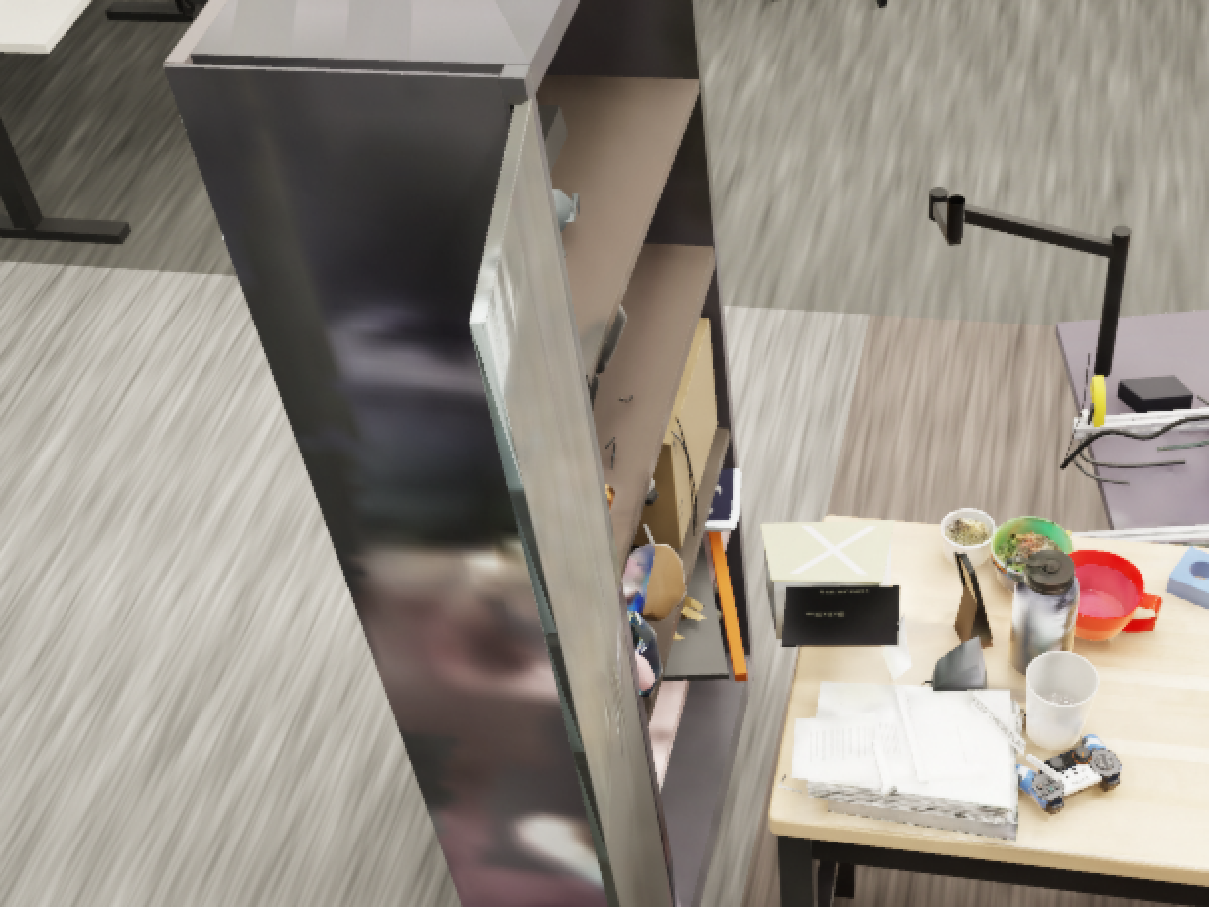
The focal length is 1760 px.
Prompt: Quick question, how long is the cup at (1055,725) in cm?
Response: ~14 centimeters.

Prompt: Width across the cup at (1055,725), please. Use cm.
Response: ~9 centimeters.

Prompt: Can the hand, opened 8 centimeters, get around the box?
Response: No.

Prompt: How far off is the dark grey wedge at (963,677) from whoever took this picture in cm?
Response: ~253 centimeters.

